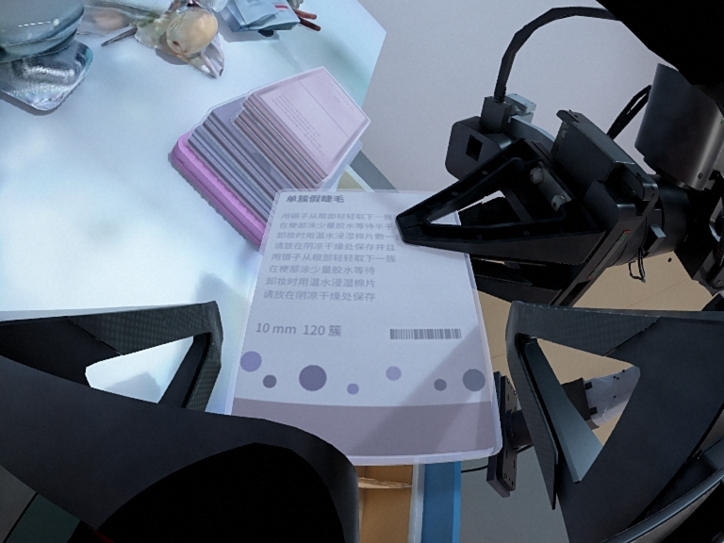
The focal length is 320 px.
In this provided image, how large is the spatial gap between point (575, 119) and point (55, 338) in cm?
18.9

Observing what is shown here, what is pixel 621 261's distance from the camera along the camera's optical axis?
13.7 centimetres

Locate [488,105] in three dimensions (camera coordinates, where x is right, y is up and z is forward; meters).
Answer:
(0.078, 0.102, 0.170)

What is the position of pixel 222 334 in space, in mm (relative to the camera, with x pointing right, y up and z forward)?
(-47, -21, 101)

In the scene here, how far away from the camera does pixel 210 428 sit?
0.015 m

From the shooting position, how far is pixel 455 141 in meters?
0.195

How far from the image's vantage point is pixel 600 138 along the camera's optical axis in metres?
0.105

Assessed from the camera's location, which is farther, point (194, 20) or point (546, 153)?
point (194, 20)

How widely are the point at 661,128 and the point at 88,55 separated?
0.344 meters

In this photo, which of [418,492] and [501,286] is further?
[418,492]

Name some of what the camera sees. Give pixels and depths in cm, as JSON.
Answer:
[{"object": "beige makeup sponge", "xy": [185, 33], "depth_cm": 18.1}, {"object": "flat rectangular pack", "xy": [243, 193], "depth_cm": 19.2}, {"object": "pink eyelash box", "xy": [305, 109], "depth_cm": 19.8}, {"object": "false eyelash pack", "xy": [222, 118], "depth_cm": 16.6}]

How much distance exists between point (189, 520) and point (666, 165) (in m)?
0.225

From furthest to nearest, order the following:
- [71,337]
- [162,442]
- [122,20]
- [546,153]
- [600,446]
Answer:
[122,20], [546,153], [600,446], [71,337], [162,442]

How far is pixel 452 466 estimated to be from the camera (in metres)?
0.349

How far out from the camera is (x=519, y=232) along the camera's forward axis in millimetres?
117

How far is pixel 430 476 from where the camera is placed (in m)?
0.358

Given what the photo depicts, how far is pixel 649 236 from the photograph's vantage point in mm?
125

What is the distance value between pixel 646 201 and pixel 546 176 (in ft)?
0.156
